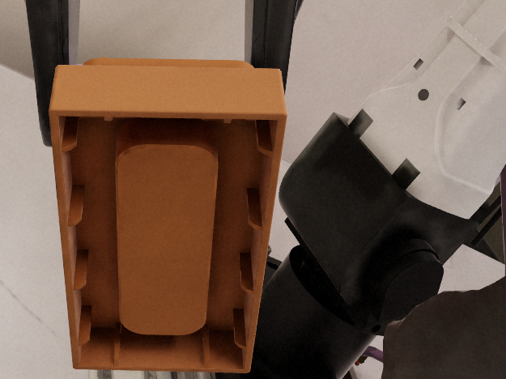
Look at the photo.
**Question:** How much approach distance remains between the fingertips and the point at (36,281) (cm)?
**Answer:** 32 centimetres forward.

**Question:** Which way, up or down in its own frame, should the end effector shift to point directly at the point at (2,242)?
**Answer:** It's down in the gripper's frame.

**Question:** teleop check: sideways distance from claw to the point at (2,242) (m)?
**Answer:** 0.08 metres left, roughly.

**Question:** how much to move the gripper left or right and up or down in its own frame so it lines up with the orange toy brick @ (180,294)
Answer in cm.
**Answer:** It's 1 centimetre right and 2 centimetres down.

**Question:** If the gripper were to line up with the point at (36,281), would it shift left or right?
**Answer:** Left, I think.

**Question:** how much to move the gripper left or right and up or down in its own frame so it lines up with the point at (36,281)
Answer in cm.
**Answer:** You'd move 6 centimetres left and 21 centimetres down.

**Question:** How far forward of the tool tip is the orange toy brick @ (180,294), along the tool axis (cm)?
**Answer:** 3 centimetres ahead.

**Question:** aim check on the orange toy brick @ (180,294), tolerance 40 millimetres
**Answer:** Yes.

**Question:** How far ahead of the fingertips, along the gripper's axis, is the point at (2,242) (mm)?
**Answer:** It's 342 millimetres.

